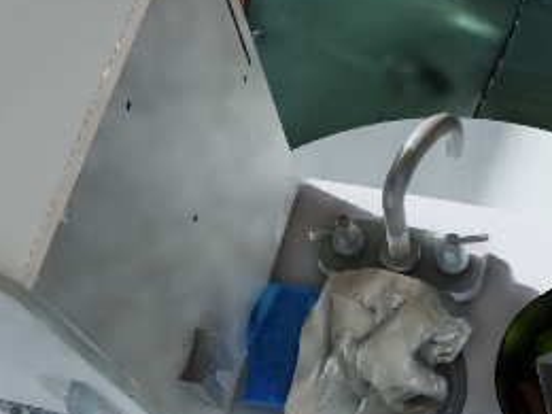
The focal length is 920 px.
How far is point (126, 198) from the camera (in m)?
0.568
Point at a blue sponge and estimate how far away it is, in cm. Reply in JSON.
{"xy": [266, 347], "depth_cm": 83.9}
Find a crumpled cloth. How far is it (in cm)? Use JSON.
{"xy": [372, 317], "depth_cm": 80.7}
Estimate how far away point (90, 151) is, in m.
0.515
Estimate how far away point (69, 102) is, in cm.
52.9
